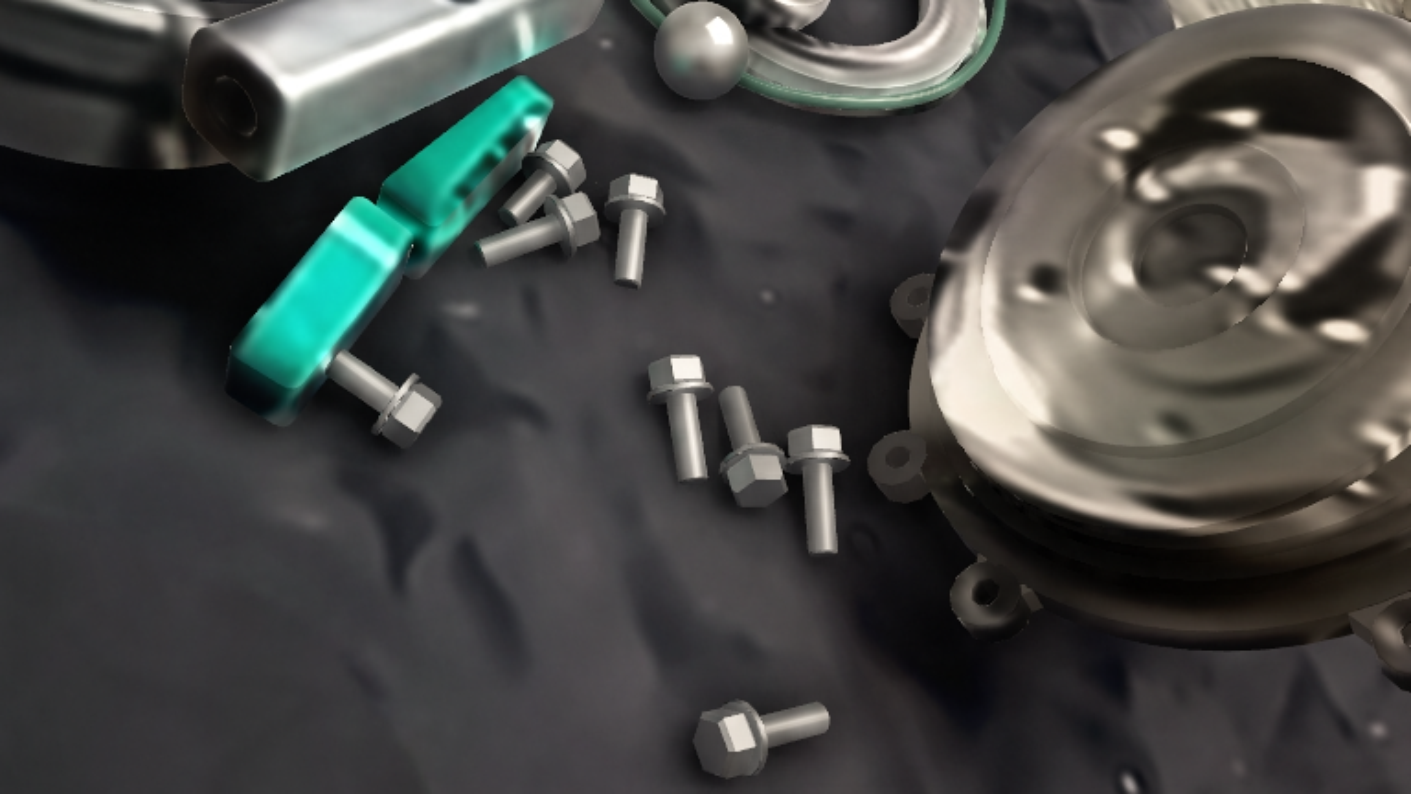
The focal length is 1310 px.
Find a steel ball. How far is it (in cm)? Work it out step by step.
Location: (710, 50)
Edge pixels: (654, 50), (749, 50)
Size in pixels = 749 - 654 = 95 px
Real size: about 2.4 cm
Depth = focal length * real size / size in pixels = 1310 * 2.4 / 95 = 33.1 cm
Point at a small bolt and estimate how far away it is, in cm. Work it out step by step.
Location: (397, 408)
Edge pixels: (332, 357), (424, 426)
Size in pixels = sqrt((424 - 332)^2 + (426 - 357)^2) = 115 px
Real size: about 2.2 cm
Depth = focal length * real size / size in pixels = 1310 * 2.2 / 115 = 25.1 cm
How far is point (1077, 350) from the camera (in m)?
0.25
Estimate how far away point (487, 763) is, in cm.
23.3
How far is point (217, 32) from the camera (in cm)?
20.1
